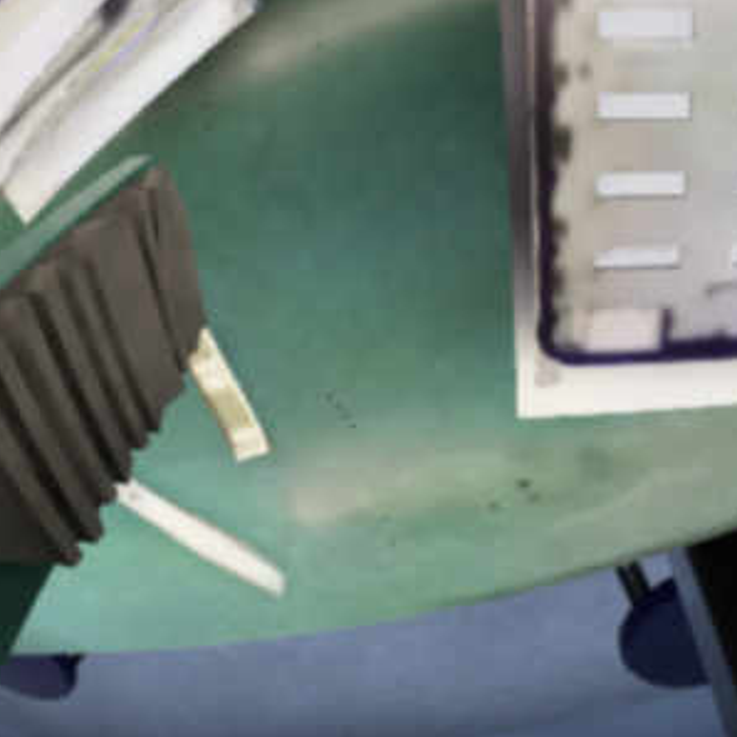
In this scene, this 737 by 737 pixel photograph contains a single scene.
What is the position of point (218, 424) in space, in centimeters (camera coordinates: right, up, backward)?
(-6.4, -2.4, -28.8)

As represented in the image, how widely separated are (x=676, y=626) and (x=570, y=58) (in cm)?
89.2

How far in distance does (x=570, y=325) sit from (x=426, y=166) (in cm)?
9.7

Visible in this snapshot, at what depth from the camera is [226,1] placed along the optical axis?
0.142m

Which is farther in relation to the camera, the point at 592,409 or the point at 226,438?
the point at 226,438

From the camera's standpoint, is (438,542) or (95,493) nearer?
(95,493)

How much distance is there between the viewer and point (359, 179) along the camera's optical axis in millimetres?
227

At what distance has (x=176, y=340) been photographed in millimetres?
79

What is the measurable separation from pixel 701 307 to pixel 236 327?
177mm

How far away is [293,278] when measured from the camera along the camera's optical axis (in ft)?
0.818

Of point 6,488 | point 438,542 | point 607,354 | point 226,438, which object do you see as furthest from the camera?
point 438,542

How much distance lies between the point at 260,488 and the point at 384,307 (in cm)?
11.0

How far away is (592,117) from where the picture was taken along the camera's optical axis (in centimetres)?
12.0

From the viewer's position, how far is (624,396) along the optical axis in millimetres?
162

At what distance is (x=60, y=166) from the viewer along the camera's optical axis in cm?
16.5

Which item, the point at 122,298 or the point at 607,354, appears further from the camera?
the point at 607,354

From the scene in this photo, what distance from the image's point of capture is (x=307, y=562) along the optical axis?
331 millimetres

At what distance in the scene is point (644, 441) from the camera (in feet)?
0.895

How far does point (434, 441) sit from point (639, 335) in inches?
5.69

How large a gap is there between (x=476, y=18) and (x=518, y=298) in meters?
0.104

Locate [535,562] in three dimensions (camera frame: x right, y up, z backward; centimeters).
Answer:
(7.8, -9.6, -31.7)

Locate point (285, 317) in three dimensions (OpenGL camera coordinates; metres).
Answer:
(-0.032, 0.019, -0.259)

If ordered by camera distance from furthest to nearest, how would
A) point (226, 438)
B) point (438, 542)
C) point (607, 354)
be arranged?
point (438, 542), point (226, 438), point (607, 354)
